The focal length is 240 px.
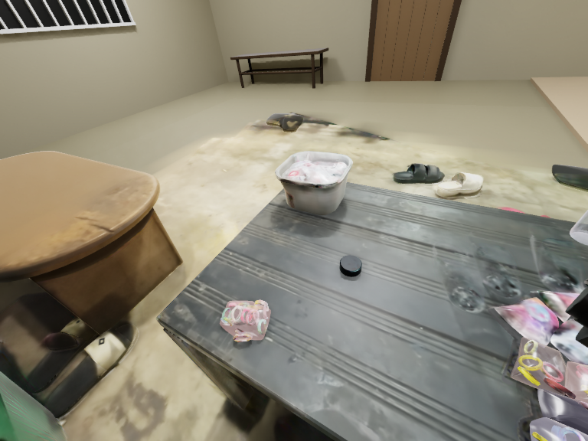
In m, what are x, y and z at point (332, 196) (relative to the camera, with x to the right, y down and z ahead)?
(0.078, -0.049, 0.479)

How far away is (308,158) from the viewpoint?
0.577 metres

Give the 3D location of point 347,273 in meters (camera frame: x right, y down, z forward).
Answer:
(0.088, 0.087, 0.387)

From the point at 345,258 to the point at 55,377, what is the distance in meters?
0.936

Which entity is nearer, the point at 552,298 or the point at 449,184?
the point at 552,298

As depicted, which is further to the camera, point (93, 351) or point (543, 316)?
point (93, 351)

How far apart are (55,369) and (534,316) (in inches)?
45.30

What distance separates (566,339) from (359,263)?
0.247m

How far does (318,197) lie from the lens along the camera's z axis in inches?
18.77

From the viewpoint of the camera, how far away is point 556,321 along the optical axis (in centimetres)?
29.5

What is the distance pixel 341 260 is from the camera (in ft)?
1.311

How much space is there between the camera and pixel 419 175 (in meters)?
1.289

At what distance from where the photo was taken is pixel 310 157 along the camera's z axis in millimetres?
574

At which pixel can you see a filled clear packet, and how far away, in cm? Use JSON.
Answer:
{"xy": [251, 326], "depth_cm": 32.2}

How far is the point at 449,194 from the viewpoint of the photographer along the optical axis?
1188 mm

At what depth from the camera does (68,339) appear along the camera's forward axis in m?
0.761

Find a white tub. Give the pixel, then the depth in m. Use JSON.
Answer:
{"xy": [323, 202], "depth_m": 0.484}

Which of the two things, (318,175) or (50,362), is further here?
(50,362)
